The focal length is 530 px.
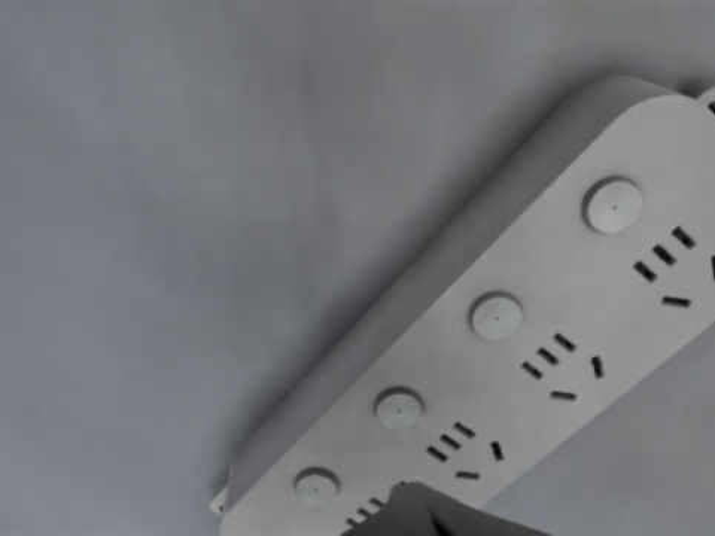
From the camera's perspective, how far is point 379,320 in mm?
170

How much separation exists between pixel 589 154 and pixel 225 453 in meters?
0.17

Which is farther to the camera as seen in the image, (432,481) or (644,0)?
(432,481)

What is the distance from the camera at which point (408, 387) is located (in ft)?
0.53

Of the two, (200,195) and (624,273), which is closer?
(624,273)

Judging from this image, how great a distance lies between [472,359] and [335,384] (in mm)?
44

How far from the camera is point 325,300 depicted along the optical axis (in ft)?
0.60

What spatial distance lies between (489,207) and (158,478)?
170mm

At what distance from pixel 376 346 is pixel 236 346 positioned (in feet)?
0.19

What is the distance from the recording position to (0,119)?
0.16 metres

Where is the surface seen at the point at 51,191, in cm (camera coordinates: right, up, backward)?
(-9.6, 2.4, -16.5)

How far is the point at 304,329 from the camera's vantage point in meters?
0.19

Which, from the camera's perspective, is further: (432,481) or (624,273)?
(432,481)

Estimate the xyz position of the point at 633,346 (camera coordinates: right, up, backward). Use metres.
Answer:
(0.081, -0.023, -0.154)

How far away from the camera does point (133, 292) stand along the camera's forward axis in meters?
0.18

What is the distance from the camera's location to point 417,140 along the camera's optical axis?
15.9cm

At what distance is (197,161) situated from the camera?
0.16 metres
